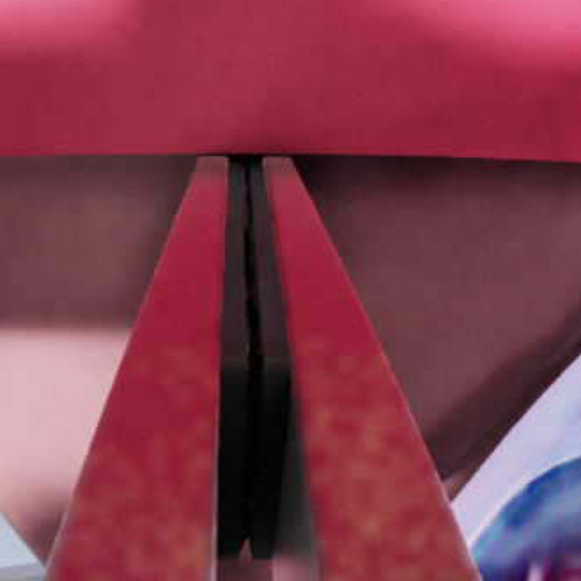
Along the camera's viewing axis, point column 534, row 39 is 8.0 cm out.
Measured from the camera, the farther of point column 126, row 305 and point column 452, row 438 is point column 452, row 438.
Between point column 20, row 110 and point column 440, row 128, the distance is 5.8 cm.
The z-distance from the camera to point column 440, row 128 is 8.5 cm.
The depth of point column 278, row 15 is 7.4 cm.
